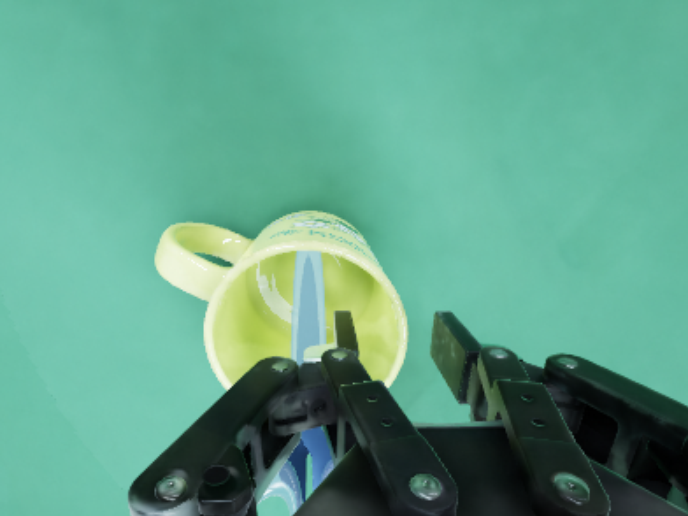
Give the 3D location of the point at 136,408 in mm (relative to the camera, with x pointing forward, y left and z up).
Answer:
(267, 155, -113)

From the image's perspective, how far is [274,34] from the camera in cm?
21.8

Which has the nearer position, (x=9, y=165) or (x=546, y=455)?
(x=546, y=455)

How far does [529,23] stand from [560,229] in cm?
11.4

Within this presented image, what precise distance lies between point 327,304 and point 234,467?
0.179 metres

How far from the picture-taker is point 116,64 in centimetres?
21.7

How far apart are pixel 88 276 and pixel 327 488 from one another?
23.8cm

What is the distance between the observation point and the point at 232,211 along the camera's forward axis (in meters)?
0.239

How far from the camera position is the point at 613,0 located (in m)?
0.228

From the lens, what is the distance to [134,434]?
273 mm

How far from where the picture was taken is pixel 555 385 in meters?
0.115

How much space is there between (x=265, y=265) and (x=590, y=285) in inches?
8.35

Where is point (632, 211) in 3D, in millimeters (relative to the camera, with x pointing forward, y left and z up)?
(256, -175, 25)

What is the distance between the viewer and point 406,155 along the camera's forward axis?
238mm

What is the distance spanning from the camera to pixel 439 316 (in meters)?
0.158

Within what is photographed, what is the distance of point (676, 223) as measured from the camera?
260 millimetres

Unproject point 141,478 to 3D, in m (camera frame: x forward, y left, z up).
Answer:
(0.068, 0.040, -0.043)

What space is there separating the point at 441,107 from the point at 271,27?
0.331 ft
